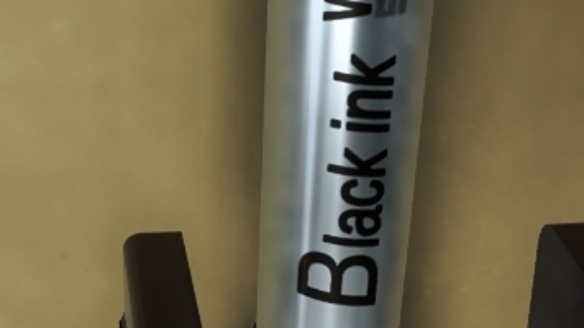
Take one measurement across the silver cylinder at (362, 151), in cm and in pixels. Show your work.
Actual size ≈ 2.0 cm
Opposite edges: (262, 148), (418, 153)
Apparent size = √((418 - 262)² + (153 - 148)²) = 156 px
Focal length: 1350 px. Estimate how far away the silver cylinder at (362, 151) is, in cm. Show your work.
Distance from the camera = focal length × actual size / apparent size = 1350 × 2.0 / 156 = 17.3 cm
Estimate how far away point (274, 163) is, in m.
0.180
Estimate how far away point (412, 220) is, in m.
0.204
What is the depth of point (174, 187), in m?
0.201
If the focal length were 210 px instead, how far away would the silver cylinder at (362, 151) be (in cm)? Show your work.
Distance from the camera = focal length × actual size / apparent size = 210 × 2.0 / 156 = 2.7 cm
